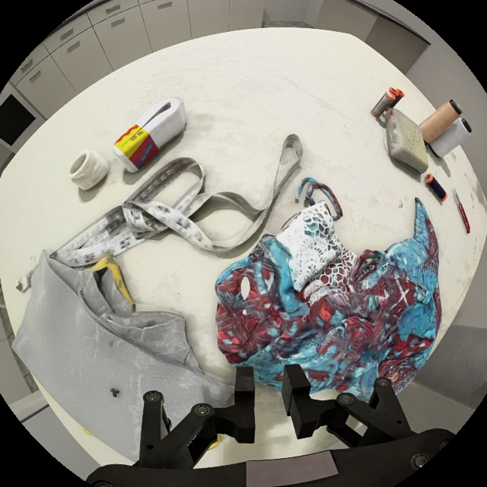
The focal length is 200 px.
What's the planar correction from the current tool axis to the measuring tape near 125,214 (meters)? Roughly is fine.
0.13 m left, then 0.09 m up
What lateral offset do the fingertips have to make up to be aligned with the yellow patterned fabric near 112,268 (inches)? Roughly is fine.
6 in left
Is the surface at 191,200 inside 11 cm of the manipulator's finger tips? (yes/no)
no
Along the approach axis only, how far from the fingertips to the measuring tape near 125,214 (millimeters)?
approximately 99 mm
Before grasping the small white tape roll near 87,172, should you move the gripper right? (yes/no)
no
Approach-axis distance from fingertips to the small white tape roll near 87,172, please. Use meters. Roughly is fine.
approximately 0.10 m
